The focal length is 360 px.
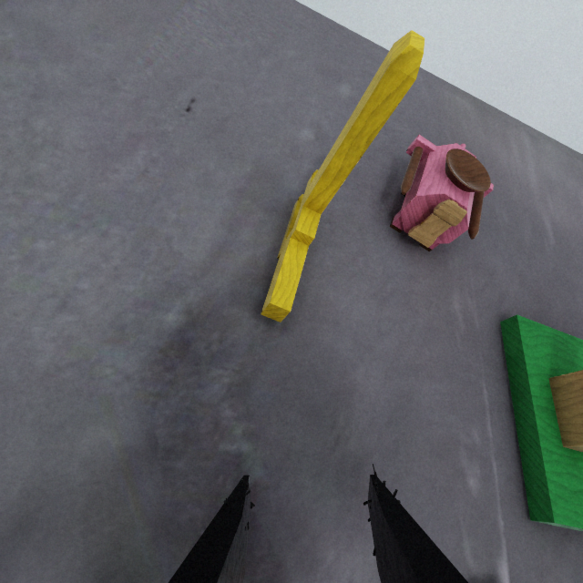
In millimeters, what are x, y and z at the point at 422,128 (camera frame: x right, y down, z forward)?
(131, -163, 363)

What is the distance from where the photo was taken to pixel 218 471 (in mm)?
165

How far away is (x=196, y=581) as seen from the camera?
0.068 m

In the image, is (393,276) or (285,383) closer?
(285,383)

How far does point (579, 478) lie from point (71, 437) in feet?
0.915

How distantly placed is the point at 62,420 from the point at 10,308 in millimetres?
57

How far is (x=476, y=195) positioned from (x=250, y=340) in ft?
0.688

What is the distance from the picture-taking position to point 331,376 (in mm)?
207

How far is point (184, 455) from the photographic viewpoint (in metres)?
0.163

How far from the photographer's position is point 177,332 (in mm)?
186

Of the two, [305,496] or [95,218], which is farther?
[95,218]

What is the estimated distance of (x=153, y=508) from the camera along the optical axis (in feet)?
0.494

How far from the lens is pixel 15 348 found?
6.21 inches

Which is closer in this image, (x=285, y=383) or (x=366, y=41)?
(x=285, y=383)

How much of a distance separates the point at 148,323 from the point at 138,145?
120mm

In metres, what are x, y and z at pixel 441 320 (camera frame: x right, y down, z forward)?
(0.106, 0.020, 0.258)

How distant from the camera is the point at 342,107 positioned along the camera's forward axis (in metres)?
0.328
